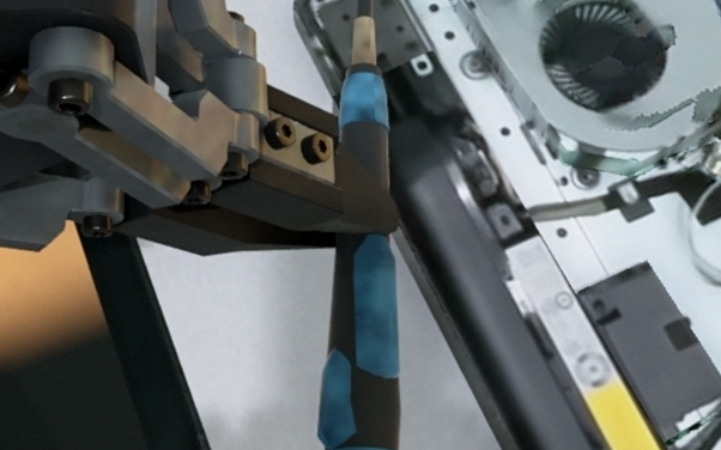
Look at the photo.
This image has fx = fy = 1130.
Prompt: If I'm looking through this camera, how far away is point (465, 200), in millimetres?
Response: 323 millimetres.

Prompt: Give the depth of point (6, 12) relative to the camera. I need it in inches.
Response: Roughly 5.2 inches from the viewpoint.

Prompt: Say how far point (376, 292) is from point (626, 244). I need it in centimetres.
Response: 12.1 centimetres

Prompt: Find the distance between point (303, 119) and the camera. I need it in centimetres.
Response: Somewhere near 20.9 centimetres.

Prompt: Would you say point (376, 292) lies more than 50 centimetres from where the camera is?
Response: No.

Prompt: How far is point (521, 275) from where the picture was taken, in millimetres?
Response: Roughly 315 millimetres.

